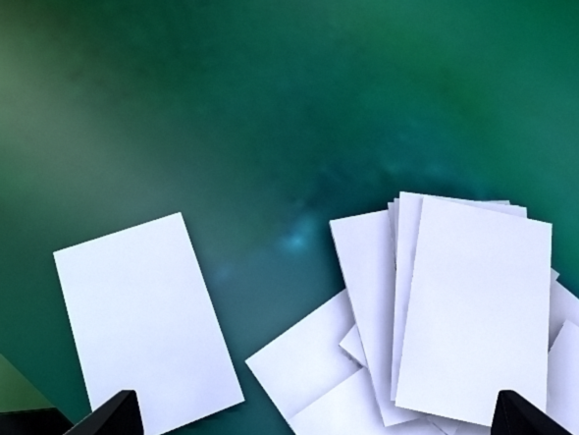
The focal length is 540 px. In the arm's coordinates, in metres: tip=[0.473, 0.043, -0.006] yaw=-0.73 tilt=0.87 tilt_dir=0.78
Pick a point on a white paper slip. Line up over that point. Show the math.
White paper slip: pixel (121, 323)
Spot straight below the gripper: (297, 429)
Offset right in the picture: about -0.069 m
Offset up in the picture: about 0.039 m
Picture right, in the arm's axes = (cos(yaw), sin(yaw)) = (cos(-0.73), sin(-0.73)) = (0.745, -0.667)
Picture up, in the arm's axes = (-sin(yaw), cos(yaw)) = (0.667, 0.745)
Move = offset right * picture right + offset up * picture up = -0.069 * (0.745, -0.667) + 0.039 * (0.667, 0.745) = (-0.025, 0.075) m
New position = tip + move = (0.473, 0.043) + (-0.025, 0.075) = (0.448, 0.118) m
Length of the move = sqrt((-0.025)^2 + 0.075^2) = 0.079 m
Lined up to begin with (within 0.02 m)? 0.079 >= 0.02, so no
